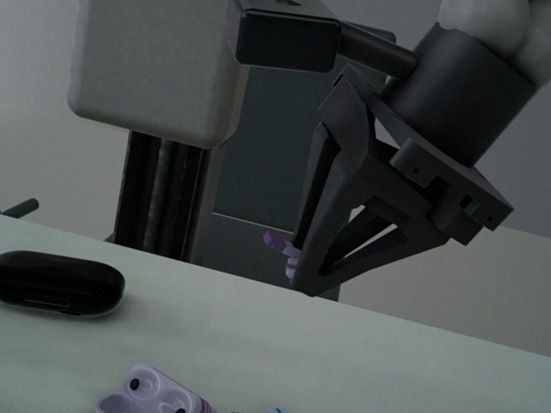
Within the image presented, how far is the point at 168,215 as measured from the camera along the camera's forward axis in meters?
0.87

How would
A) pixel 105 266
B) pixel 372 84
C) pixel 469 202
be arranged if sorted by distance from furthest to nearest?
pixel 105 266, pixel 372 84, pixel 469 202

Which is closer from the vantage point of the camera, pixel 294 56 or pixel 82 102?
pixel 294 56

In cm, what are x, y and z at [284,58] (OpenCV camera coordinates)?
(0.4, -6.0, 29.0)

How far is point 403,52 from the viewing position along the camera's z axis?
31.7 centimetres

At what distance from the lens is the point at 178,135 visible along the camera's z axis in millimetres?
713

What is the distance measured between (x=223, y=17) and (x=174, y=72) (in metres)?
0.07

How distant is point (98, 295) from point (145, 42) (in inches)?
11.91

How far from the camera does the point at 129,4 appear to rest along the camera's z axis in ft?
2.24

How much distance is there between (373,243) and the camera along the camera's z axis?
14.07 inches

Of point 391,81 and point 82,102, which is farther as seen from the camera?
point 82,102

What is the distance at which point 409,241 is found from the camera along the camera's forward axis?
343 millimetres

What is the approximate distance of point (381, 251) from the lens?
1.147ft

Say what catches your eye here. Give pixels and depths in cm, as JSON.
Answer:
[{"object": "lavender earbud case", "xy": [164, 400], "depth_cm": 37.6}, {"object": "black earbud case", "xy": [26, 281], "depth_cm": 47.0}]

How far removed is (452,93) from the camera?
0.31 meters

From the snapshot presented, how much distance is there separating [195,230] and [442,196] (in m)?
0.57

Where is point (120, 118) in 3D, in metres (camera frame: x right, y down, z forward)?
(-0.154, -0.087, 0.715)

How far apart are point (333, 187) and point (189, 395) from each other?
0.14m
